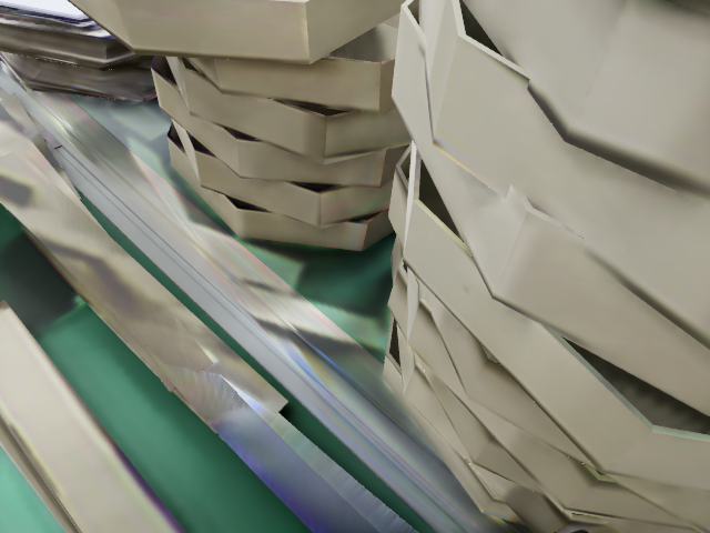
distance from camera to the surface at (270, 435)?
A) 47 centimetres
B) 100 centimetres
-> A
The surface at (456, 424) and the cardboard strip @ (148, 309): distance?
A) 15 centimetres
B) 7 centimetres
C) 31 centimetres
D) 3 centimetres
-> C
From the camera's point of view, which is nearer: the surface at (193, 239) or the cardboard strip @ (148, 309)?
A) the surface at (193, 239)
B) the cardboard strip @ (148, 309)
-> B
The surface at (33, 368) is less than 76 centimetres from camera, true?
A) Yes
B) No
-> A
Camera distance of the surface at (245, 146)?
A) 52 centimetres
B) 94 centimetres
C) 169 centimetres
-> A
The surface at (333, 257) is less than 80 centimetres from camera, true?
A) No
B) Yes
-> B
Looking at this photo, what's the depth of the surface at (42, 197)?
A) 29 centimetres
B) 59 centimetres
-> B
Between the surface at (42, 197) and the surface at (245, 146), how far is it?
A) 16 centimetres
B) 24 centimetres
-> B
